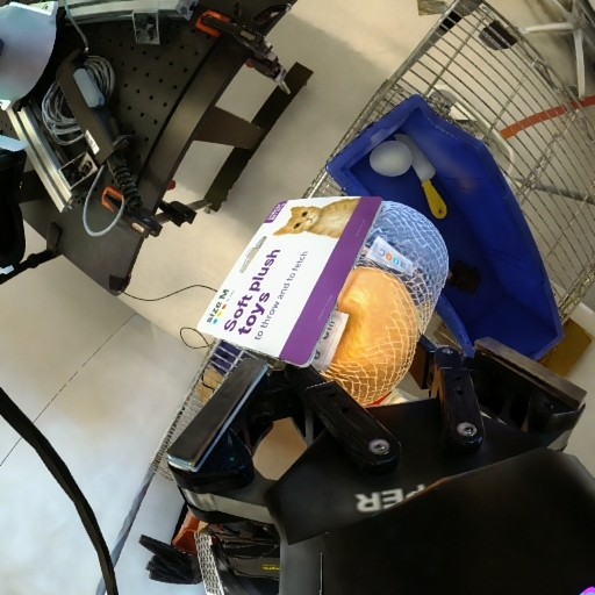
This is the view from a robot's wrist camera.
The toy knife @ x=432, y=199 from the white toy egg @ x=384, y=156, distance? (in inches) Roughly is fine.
Approximately 4in

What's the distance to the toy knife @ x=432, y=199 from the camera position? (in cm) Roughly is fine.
Approximately 34cm

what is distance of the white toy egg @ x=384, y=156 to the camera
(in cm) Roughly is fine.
Approximately 30cm

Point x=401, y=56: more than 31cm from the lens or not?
Yes

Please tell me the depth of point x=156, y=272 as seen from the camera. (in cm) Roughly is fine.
Approximately 123cm

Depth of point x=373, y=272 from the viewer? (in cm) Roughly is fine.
Approximately 12cm

